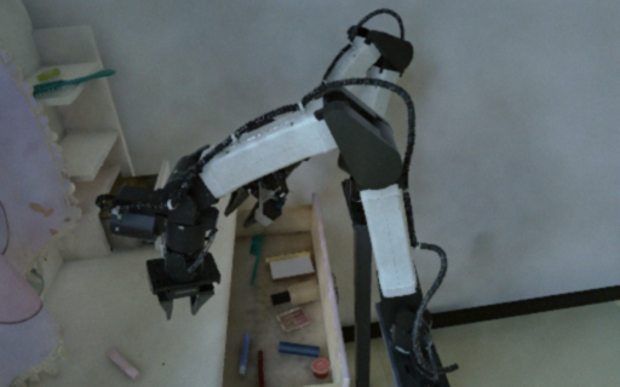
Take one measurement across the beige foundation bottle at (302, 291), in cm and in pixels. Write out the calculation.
Physical size ~ 6.5 cm
Endpoints: (290, 295), (318, 288)
Size in pixels = sqrt((318 - 290)**2 + (295 - 288)**2) = 29 px
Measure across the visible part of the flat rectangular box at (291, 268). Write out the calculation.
Physical size ~ 10.2 cm
Endpoints: (271, 272), (312, 265)
Size in pixels = sqrt((312 - 271)**2 + (272 - 265)**2) = 42 px
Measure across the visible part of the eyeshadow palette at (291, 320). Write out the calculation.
Physical size ~ 6.0 cm
Endpoints: (280, 325), (306, 315)
Size in pixels = sqrt((306 - 280)**2 + (325 - 315)**2) = 28 px
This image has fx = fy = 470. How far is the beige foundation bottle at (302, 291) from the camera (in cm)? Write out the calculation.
Depth = focal length * physical size / size in pixels = 470 * 6.5 / 29 = 105.3 cm
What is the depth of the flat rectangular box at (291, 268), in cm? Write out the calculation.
Depth = focal length * physical size / size in pixels = 470 * 10.2 / 42 = 114.1 cm
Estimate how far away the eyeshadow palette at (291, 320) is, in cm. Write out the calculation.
Depth = focal length * physical size / size in pixels = 470 * 6.0 / 28 = 100.7 cm
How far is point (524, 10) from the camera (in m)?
1.203
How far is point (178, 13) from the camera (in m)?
1.085
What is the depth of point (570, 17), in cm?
123.1
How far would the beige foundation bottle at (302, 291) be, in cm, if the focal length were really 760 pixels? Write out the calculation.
Depth = focal length * physical size / size in pixels = 760 * 6.5 / 29 = 170.3 cm
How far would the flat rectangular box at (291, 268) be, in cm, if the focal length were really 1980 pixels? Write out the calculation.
Depth = focal length * physical size / size in pixels = 1980 * 10.2 / 42 = 480.9 cm
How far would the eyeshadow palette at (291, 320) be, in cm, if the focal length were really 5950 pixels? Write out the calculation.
Depth = focal length * physical size / size in pixels = 5950 * 6.0 / 28 = 1275.0 cm
